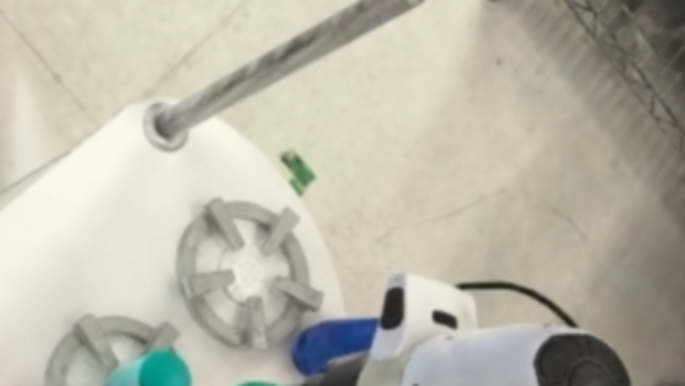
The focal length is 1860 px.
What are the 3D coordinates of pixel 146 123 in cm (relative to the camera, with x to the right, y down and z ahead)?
(-16.9, -6.0, 159.8)

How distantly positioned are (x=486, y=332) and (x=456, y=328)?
0.283ft

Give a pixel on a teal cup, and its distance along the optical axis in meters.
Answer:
(142, 377), 1.510 meters

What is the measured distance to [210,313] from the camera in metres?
1.576

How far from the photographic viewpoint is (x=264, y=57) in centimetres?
146.8

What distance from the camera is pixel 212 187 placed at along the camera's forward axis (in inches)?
63.99

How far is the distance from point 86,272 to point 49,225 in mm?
49

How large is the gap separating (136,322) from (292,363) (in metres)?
0.163

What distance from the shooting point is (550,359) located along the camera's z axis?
3.642ft

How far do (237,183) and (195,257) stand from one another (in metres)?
0.093

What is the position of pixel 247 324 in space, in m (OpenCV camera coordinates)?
(-0.081, 0.113, 1.586)

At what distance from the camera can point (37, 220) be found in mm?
1516

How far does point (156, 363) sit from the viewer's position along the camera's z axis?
148.5 centimetres

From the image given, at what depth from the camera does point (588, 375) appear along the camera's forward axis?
1116 millimetres

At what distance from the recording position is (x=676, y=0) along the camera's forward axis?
8.072 ft
